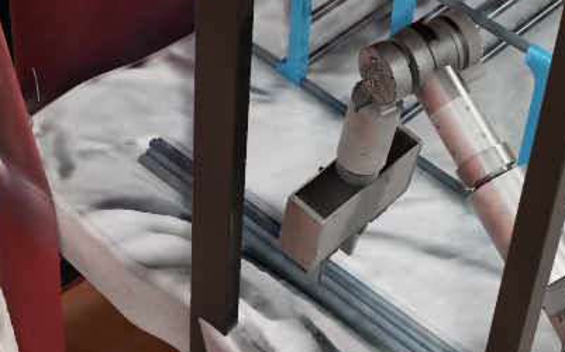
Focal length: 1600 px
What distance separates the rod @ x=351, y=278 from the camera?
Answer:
1.72 m, roughly.
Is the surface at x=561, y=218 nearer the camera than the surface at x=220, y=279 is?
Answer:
yep
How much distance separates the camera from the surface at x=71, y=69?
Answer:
It's 1.94 m away.
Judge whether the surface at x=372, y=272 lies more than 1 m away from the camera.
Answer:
yep
